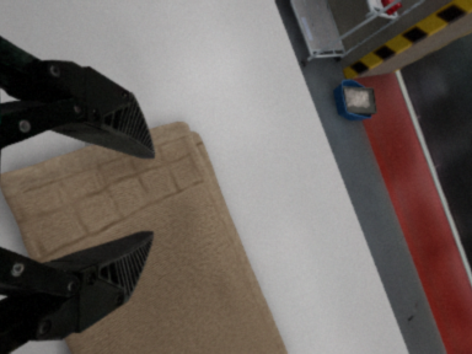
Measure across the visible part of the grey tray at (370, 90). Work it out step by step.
Actual size: about 19.5 cm
Edges: (360, 87), (360, 115)
Size in the image = 115 - 87 = 28 px
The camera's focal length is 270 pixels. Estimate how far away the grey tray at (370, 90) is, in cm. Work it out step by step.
Depth = focal length * actual size / size in the image = 270 * 19.5 / 28 = 188.0 cm
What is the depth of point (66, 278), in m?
0.102
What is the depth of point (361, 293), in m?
0.414
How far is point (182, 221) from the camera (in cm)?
26.4
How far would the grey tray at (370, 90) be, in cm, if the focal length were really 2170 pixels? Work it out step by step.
Depth = focal length * actual size / size in the image = 2170 * 19.5 / 28 = 1511.2 cm
